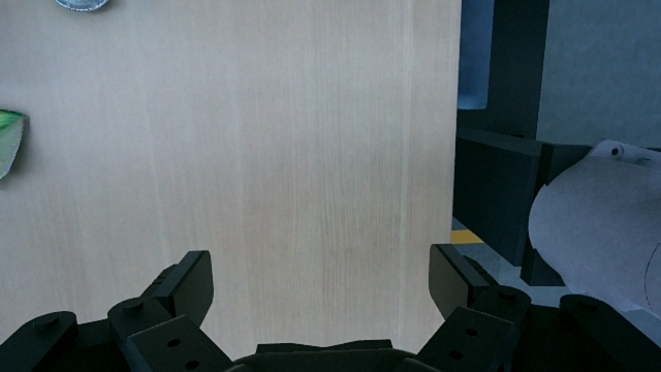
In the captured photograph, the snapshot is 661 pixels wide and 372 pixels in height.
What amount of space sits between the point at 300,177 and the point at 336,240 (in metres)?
0.09

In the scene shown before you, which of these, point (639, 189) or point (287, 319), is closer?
point (639, 189)

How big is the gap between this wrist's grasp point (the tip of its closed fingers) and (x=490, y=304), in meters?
0.07

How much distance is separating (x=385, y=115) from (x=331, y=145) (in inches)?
2.74

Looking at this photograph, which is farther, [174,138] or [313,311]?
[313,311]

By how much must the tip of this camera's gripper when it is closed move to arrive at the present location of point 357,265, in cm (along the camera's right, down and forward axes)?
(3.7, 6.5, 30.3)

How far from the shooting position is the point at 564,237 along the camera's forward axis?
393mm

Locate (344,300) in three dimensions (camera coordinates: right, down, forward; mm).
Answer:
(17, 142, 466)

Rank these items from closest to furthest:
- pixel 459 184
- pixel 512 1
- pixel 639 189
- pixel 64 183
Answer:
pixel 639 189
pixel 64 183
pixel 459 184
pixel 512 1

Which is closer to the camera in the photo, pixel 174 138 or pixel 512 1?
pixel 174 138

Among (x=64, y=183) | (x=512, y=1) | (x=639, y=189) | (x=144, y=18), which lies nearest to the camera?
(x=639, y=189)

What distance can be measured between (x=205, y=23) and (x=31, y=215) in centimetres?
29.1

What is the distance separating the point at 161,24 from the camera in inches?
15.14

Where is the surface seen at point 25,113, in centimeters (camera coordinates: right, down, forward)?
(-32.4, -7.7, 39.7)

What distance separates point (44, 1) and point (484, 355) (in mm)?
488

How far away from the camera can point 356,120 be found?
1.368ft

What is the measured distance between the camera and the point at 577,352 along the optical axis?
0.10m

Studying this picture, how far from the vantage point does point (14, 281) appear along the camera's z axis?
438mm

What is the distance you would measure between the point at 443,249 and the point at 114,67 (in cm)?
39.8

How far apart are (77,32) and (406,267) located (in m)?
0.44

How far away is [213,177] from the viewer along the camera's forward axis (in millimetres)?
423

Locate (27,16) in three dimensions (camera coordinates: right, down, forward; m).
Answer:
(-0.305, -0.171, 0.376)

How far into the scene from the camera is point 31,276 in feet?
1.44

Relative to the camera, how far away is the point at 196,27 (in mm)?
387

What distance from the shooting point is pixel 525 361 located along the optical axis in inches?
3.91

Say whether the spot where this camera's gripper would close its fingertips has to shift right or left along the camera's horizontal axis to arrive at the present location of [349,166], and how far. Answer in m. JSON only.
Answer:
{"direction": "right", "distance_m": 0.026}

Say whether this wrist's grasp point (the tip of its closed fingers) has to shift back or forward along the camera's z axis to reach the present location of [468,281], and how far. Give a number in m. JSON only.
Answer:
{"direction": "back", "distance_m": 0.040}
